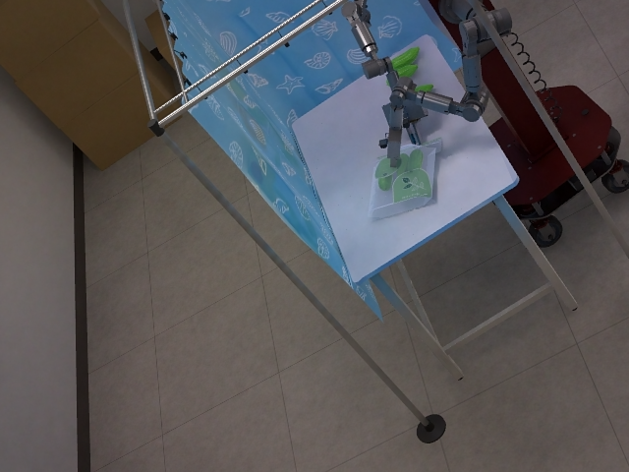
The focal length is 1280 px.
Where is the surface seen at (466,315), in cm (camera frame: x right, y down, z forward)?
(59.6, 31.0, 501.0)

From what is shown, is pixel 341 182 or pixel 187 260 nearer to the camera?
pixel 341 182

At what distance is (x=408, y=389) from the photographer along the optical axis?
4.932m

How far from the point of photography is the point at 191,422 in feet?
17.966

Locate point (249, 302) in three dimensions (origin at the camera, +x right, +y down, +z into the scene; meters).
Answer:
(-0.295, 0.299, 5.761)

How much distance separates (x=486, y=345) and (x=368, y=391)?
0.515m

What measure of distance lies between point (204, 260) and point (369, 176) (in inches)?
66.14

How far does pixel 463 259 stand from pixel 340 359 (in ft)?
2.126

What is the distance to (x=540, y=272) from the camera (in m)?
4.941

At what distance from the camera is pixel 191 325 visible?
19.282 feet

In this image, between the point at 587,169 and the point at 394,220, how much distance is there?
0.824 meters

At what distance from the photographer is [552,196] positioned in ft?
15.816

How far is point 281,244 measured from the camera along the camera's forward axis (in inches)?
231.97

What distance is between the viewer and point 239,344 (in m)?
5.619

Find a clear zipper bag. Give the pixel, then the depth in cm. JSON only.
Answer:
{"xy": [389, 185], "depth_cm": 447.0}

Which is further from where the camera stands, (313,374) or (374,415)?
(313,374)

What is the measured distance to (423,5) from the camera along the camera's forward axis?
176.95 inches

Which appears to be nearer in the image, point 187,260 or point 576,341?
point 576,341
